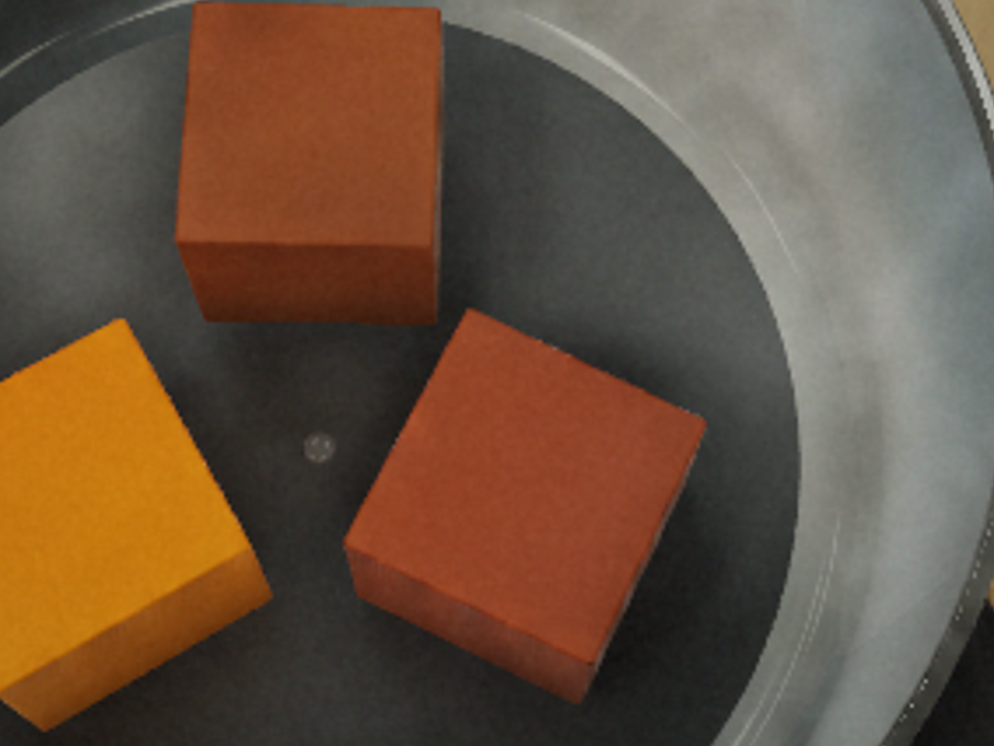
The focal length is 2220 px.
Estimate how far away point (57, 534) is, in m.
0.199
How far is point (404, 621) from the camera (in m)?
0.224
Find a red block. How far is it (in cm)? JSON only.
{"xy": [299, 103], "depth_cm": 21.7}
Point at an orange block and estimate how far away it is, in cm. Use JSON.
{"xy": [110, 523], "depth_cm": 20.0}
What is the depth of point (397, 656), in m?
0.222
